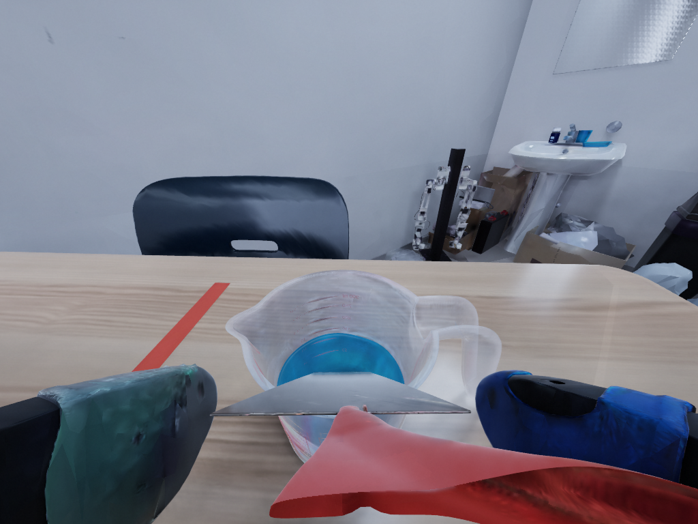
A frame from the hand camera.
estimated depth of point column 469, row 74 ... 54.9 in
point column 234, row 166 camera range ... 33.7 in
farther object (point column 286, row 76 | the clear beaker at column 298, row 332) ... point column 286, row 76
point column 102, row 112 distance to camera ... 24.3 in
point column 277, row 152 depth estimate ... 36.5 in
